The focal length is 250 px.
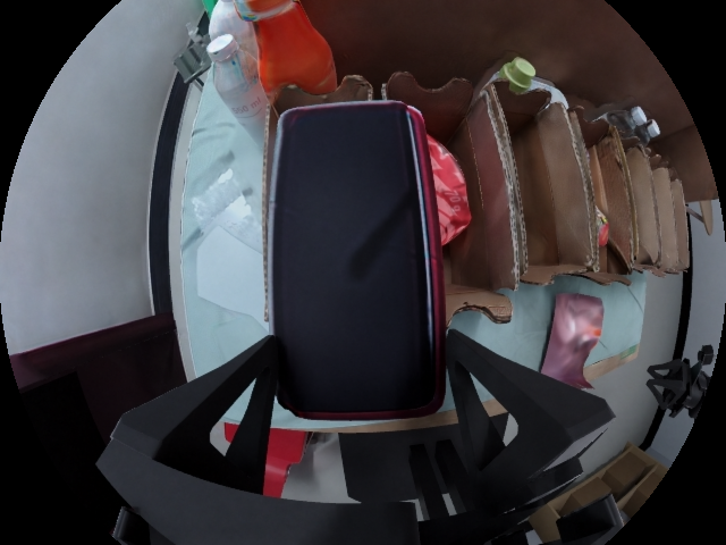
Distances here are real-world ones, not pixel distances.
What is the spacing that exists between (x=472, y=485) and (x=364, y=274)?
0.104 meters

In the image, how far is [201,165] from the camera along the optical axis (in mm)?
387

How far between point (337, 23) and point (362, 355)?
0.312 m

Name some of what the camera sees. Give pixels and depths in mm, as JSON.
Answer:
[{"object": "black red phone", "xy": [324, 278], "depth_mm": 112}, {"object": "brown cardboard box", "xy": [554, 232], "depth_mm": 257}]

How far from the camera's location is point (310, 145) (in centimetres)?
12.0

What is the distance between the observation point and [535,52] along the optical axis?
0.187 m

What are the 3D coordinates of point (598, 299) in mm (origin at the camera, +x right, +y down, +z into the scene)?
(484, 55, 353)

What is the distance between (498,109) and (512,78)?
110 mm

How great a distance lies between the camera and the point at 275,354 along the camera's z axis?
0.344 feet

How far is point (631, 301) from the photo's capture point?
40.3 cm

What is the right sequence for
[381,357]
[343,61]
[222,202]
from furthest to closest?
[222,202]
[343,61]
[381,357]

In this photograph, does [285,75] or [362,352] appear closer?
[362,352]

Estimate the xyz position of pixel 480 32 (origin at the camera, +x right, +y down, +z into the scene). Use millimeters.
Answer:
(143, -292, 180)

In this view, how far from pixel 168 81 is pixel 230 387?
4.767 ft

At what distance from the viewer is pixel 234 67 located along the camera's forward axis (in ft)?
0.616

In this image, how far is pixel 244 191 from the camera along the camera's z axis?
0.387 m

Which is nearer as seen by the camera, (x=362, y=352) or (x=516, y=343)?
(x=362, y=352)

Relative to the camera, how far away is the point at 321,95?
0.210 metres
